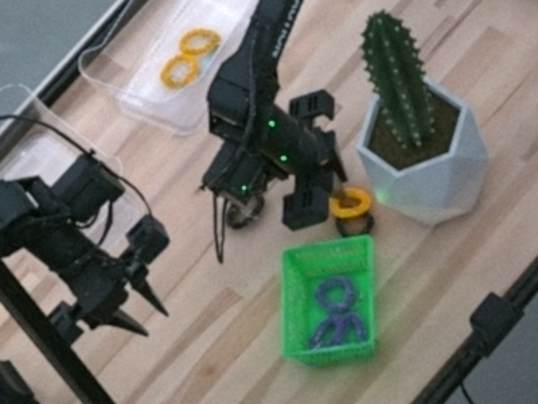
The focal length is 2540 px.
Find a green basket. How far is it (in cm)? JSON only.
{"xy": [335, 354], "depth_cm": 311.1}
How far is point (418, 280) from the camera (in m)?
3.163
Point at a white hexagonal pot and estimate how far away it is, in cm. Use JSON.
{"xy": [431, 185], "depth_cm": 308.5}
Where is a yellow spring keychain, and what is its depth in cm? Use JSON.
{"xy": [357, 193], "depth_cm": 324.6}
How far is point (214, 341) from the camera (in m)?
3.219
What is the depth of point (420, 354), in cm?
310.9
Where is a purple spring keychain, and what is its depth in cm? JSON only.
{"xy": [327, 282], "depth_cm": 319.1}
